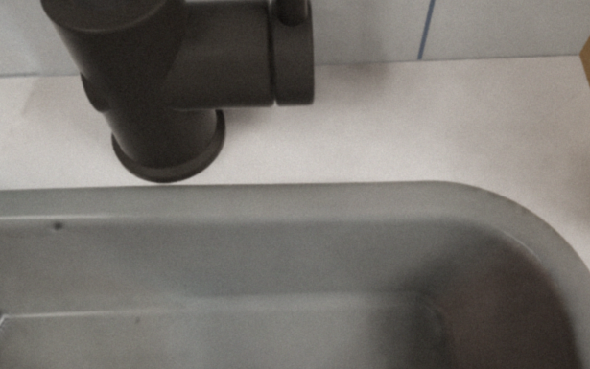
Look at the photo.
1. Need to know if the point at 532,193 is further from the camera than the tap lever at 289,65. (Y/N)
Y
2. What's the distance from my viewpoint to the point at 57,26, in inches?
Around 5.2 inches.
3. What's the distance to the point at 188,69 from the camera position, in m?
Its depth is about 0.146 meters.
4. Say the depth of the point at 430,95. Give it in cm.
Roughly 19.7 centimeters.
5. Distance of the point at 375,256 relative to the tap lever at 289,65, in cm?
They're about 7.9 centimeters apart.
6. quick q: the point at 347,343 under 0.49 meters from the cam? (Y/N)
Y
